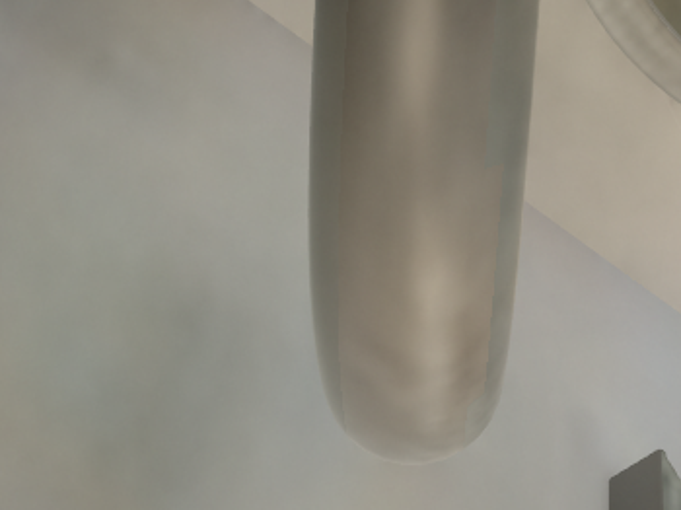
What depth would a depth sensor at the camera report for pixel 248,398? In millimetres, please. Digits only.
255
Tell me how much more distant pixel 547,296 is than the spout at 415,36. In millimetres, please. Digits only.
203
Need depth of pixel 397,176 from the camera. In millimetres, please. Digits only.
129
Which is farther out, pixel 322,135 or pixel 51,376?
pixel 51,376
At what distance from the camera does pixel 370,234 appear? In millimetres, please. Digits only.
132
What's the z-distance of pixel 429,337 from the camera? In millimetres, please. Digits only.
138
